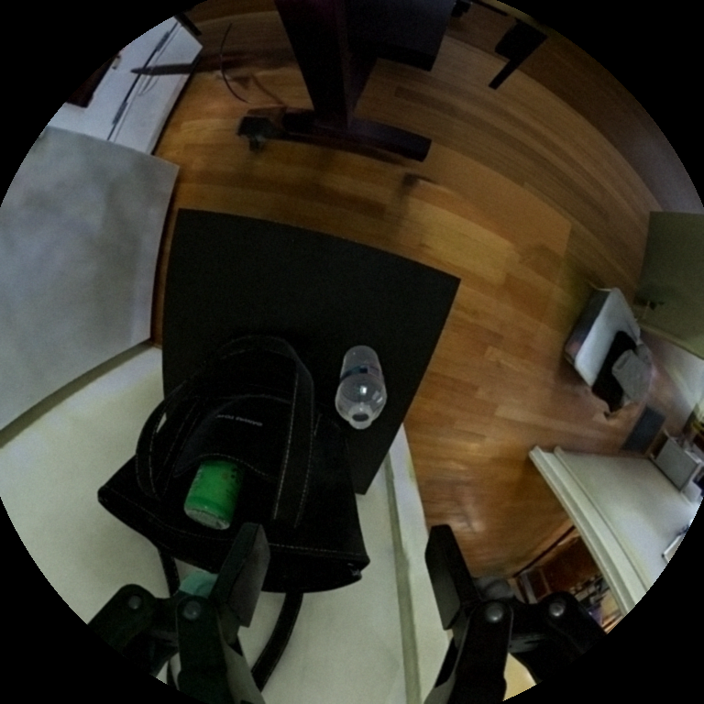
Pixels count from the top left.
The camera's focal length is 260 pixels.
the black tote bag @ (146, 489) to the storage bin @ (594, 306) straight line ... 151.8 cm
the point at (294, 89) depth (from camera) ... 59.8 cm
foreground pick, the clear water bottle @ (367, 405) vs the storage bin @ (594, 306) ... The clear water bottle
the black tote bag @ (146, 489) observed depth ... 25.1 cm
